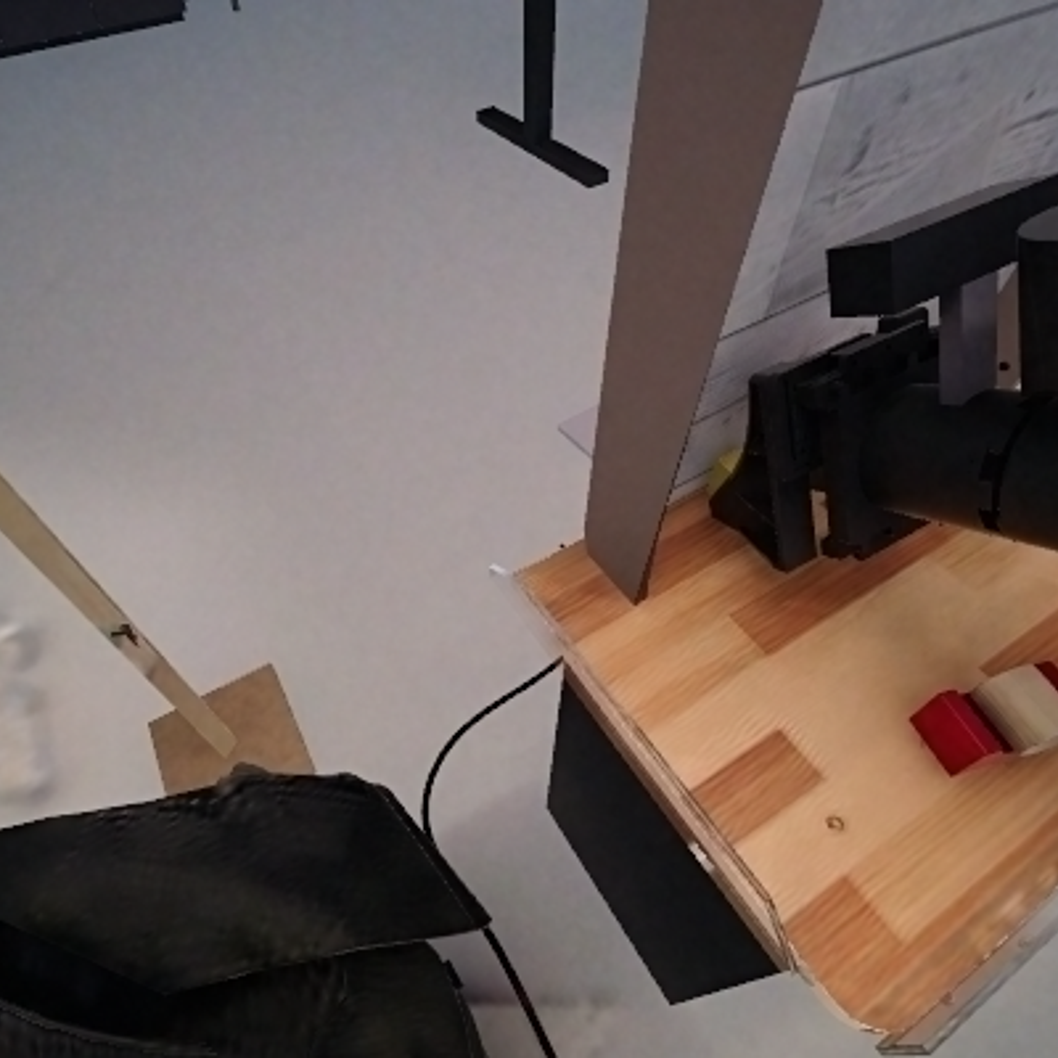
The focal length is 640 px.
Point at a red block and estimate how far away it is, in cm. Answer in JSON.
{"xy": [945, 736], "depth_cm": 29.1}
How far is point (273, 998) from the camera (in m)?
0.253
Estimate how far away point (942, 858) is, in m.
0.276
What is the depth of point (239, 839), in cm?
28.6
